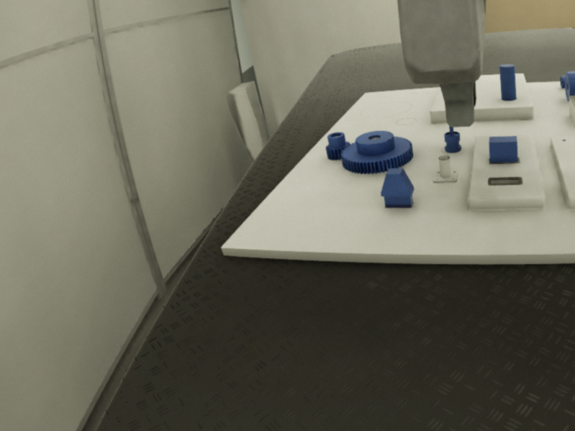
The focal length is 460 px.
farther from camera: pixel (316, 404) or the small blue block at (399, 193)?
Probably the small blue block at (399, 193).

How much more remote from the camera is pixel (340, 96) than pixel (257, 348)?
Around 418 mm, I think.

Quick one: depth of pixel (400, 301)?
Depth: 230 mm.

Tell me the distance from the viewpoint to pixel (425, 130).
Roughly 424 mm from the viewpoint.

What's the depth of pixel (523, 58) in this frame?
I'd estimate 659 mm.

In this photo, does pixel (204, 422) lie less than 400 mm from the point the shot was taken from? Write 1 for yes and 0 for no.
1

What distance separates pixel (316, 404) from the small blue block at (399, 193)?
The distance is about 160 mm.

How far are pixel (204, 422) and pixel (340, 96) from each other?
roughly 537 mm

